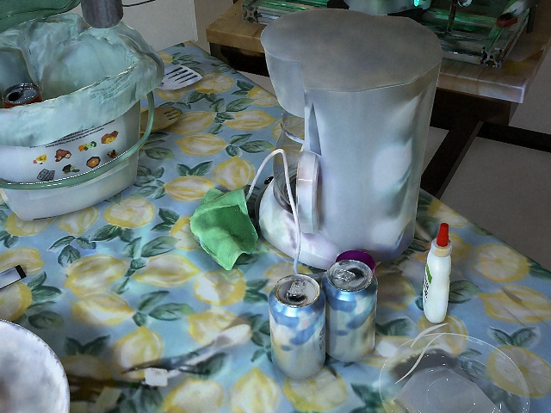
Tell me the distance between the surface at (168,228) and the coffee maker seen at (342,54).
A: 0.099 meters
B: 0.817 meters
C: 0.200 meters
D: 0.404 meters
D
Camera-to-surface at (89,8) range?
A: 0.808 meters
B: 0.568 meters
C: 1.148 meters
C
Tell me how far into the scene the soda can seen at (301,345) sits, measured from the camera.
A: 1.711 meters
B: 0.968 meters
B
Which one's further back, the coffee maker seen at (342,54) or the green cloth seen at (231,224)?
A: the green cloth
B: the coffee maker
A
Work out how far the glue bottle seen at (436,300) is from the camera's viewpoint.
A: 1.046 meters
B: 0.482 meters
A
The surface at (378,3) — depth?
A: 2.966 meters
B: 1.504 meters
C: 0.762 meters
D: 5.849 meters
B
